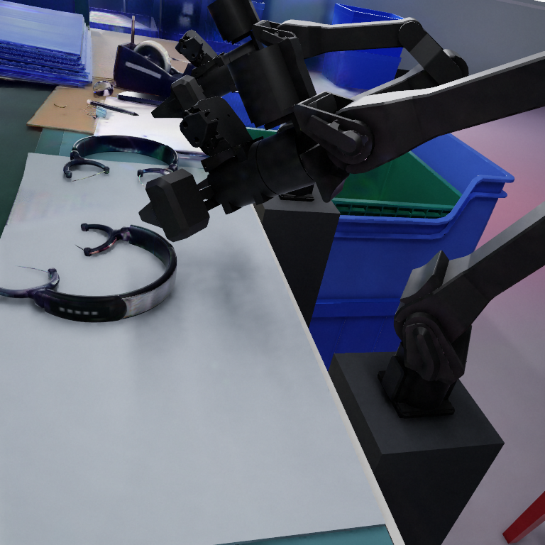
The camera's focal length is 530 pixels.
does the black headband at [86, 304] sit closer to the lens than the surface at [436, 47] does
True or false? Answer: True
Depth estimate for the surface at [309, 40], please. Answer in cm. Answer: Depth: 80.7 cm.
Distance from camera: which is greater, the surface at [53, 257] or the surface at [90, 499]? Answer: The surface at [53, 257], I'd say.
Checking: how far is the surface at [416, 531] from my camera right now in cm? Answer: I'd say 60.2 cm.
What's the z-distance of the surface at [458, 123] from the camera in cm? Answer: Close to 41.7 cm.
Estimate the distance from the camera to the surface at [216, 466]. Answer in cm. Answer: It's 44.5 cm away.
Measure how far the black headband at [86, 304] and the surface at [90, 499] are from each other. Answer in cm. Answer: Straight line: 21.4 cm.
